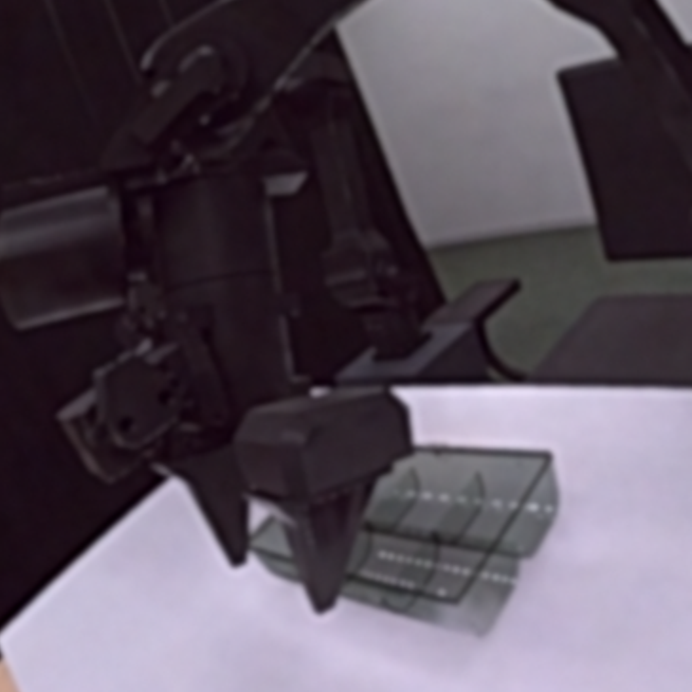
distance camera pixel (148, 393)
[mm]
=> 202
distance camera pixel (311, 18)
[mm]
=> 243
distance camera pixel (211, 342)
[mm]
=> 241
